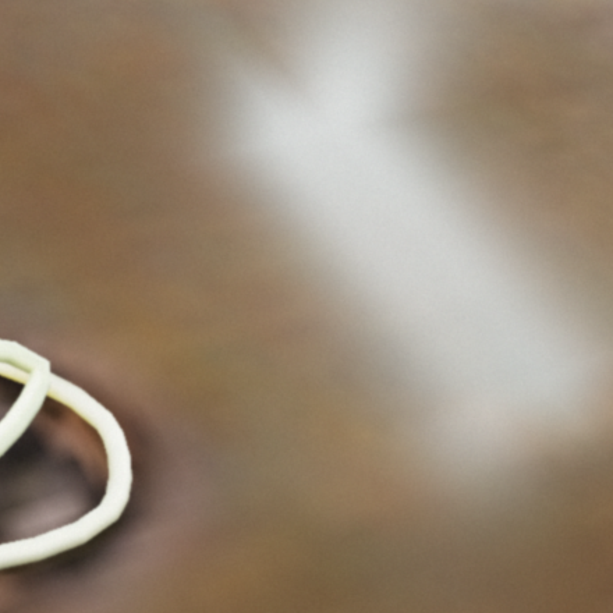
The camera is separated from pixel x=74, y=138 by 363mm.
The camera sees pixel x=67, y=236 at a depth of 334mm.
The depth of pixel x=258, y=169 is 370mm.
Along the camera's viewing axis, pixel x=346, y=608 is 269mm out.
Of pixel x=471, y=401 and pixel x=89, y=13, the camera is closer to pixel x=471, y=401.
